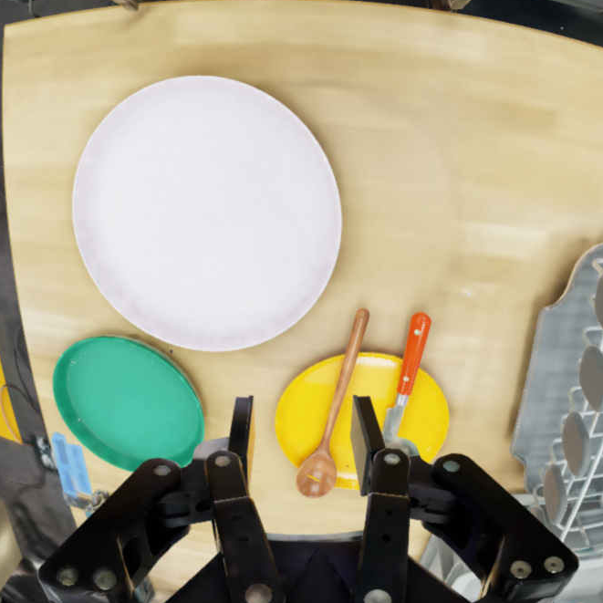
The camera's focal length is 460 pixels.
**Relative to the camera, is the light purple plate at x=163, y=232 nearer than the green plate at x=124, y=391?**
Yes.

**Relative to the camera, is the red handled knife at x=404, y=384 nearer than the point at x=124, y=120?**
No.

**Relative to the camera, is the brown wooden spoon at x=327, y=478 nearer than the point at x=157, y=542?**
No.

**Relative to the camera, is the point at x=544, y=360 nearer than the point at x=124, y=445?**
Yes.

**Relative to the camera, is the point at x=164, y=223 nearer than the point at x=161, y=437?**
Yes.

